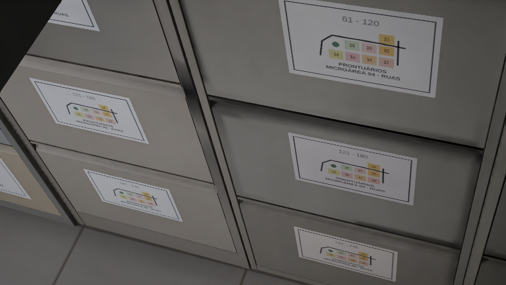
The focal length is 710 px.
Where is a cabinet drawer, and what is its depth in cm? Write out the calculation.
Location: (286, 250)
Endpoints: (247, 231), (453, 280)
Size in the image = √((453 - 247)² + (280 - 231)²) = 212 px
True size ≈ 43.5 cm
Distance = focal length · true size / size in the image = 710 · 43.5 / 212 = 145.7 cm
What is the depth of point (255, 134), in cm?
120.9
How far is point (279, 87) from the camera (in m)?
1.076
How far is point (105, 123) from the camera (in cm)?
135.0
